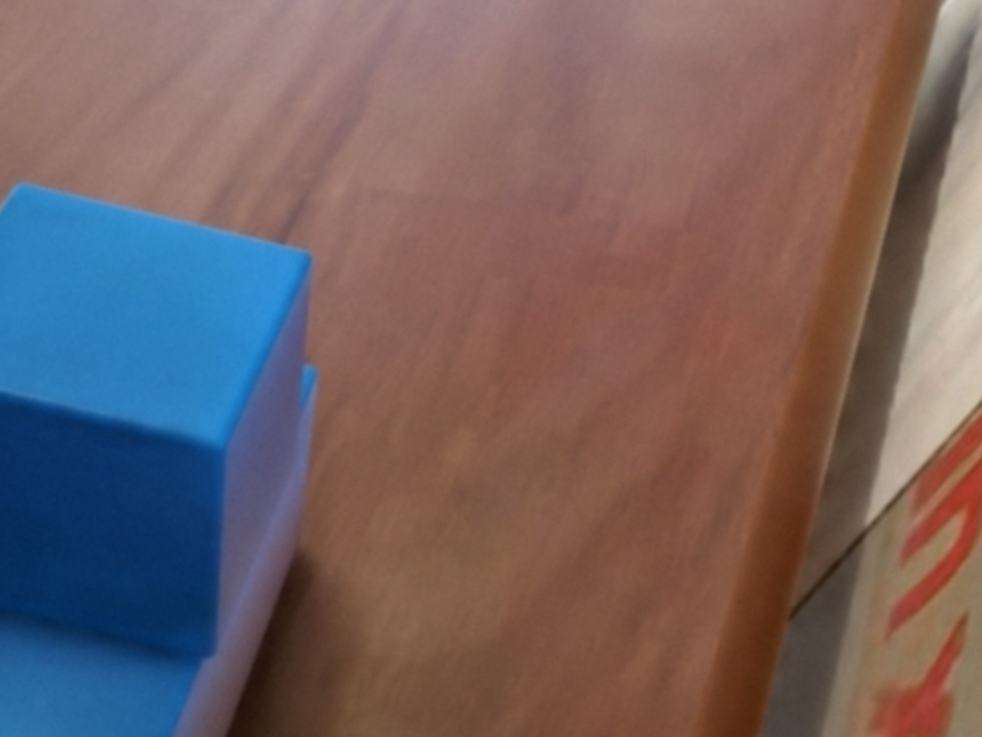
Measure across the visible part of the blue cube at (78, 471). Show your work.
Actual span ≈ 4.0 cm
Edge pixels: (43, 619), (141, 210)
Apparent span = sqrt((141 - 43)^2 + (619 - 210)^2) = 421 px
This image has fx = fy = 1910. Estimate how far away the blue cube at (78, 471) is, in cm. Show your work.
Distance from the camera = focal length * actual span / apparent span = 1910 * 4.0 / 421 = 18.1 cm
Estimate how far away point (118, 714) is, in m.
0.176
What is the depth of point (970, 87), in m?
0.393
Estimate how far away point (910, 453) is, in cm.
29.4
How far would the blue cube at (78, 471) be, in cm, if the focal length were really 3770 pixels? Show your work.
Distance from the camera = focal length * actual span / apparent span = 3770 * 4.0 / 421 = 35.8 cm
